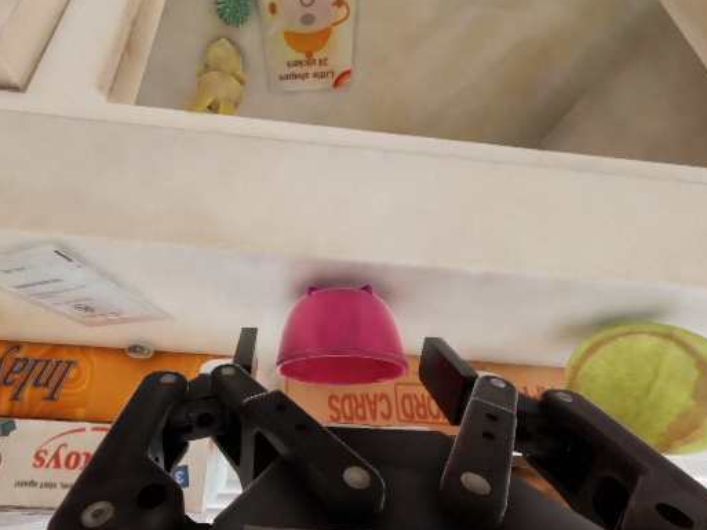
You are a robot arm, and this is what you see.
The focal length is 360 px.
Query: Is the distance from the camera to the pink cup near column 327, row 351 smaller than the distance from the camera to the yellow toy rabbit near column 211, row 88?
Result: yep
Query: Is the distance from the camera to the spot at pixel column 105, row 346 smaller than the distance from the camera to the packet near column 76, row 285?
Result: nope
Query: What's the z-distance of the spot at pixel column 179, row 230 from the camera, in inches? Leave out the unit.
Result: 5.0
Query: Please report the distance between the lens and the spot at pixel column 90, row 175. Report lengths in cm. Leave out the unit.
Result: 12.9
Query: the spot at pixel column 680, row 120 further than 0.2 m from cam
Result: yep
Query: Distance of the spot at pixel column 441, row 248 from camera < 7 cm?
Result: nope
